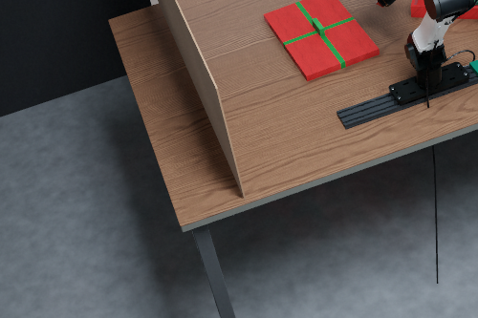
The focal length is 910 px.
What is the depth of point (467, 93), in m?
2.325
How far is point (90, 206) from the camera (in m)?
3.323
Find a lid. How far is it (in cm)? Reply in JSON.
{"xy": [327, 34], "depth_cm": 256.0}
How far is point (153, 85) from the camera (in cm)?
257.1
